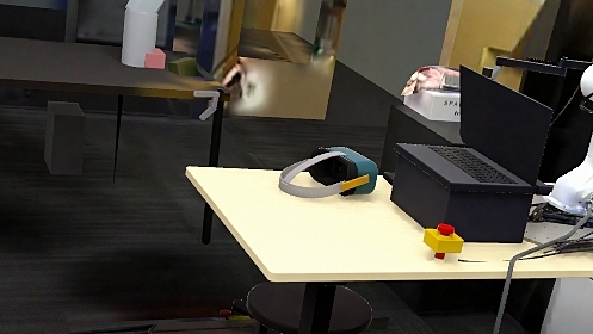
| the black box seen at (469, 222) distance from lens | 2.39 meters |
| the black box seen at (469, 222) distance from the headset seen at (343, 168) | 0.43 meters |
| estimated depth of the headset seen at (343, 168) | 2.68 meters |
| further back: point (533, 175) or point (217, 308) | point (217, 308) |
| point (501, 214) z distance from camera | 2.41 meters |
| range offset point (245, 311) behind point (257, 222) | 1.57 meters |
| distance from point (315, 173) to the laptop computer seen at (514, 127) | 0.55 meters |
